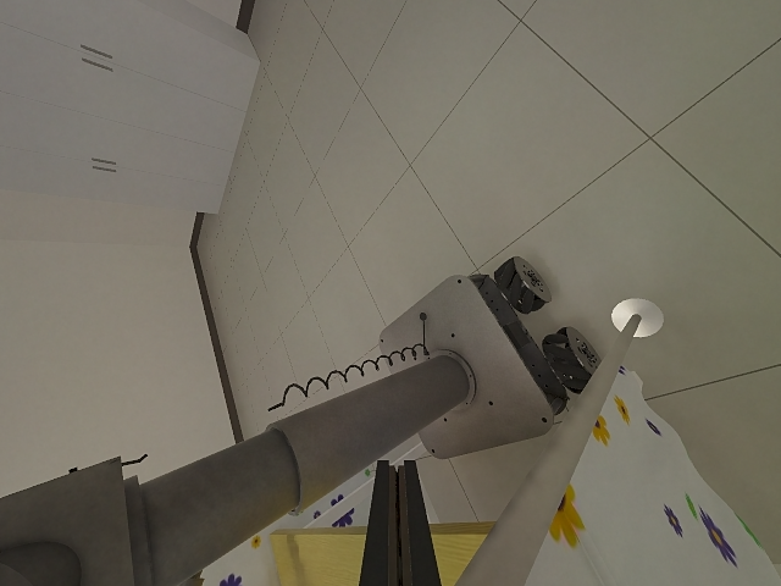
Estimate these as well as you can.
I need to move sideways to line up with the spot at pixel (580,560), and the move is 0.149 m right.
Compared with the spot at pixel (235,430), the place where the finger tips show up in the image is lower.
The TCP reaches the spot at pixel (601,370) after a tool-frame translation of 0.271 m right, 0.059 m down and 0.259 m forward.
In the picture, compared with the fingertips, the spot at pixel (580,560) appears lower.
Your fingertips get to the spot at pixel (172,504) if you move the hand 0.283 m left, 0.230 m down and 0.237 m forward.
